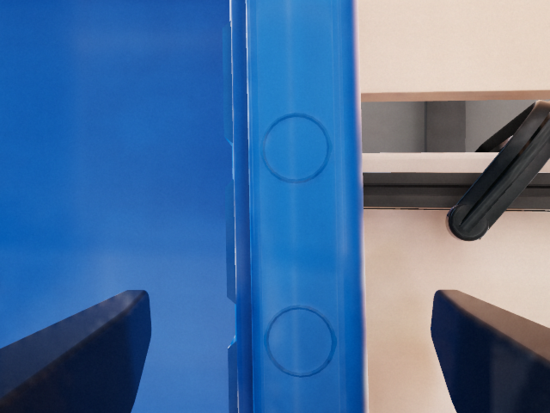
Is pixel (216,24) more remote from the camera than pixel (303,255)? yes
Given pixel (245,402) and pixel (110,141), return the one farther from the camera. pixel (110,141)
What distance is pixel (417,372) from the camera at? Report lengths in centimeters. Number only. 28.5
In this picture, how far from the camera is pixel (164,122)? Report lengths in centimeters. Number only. 29.2
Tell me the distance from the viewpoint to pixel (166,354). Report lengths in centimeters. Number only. 28.8
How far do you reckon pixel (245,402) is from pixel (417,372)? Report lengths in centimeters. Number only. 22.1
